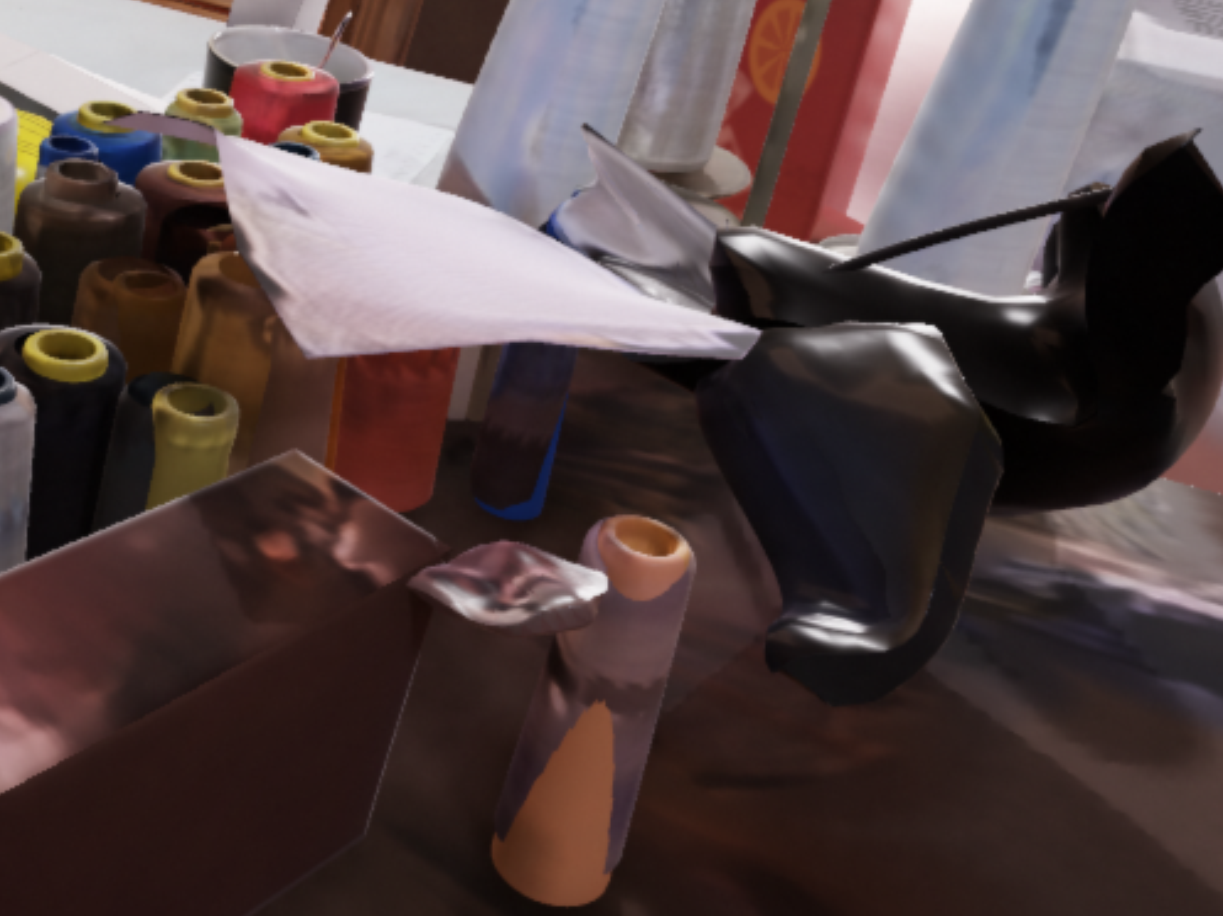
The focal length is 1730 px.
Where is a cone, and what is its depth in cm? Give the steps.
Position in the image: (591, 730)
Opposite edges: (540, 900), (641, 517)
Span in the image = √((641 − 540)² + (900 − 517)²) = 396 px
True span ≈ 11.4 cm
Depth = focal length × true span ÷ span in the image = 1730 × 11.4 ÷ 396 = 49.8 cm
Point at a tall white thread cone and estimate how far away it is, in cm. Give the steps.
Position in the image: (1054, 75)
Opposite edges: (937, 72), (1082, 138)
Span in the image = √((1082 − 937)² + (138 − 72)²) = 159 px
True span ≈ 6.3 cm
Depth = focal length × true span ÷ span in the image = 1730 × 6.3 ÷ 159 = 68.5 cm
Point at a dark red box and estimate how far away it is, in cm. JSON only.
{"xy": [252, 705], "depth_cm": 39.3}
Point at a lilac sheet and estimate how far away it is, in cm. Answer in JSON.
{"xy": [350, 247], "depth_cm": 48.2}
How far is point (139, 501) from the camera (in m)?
0.486
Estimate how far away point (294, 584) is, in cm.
41.1
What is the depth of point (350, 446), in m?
0.639
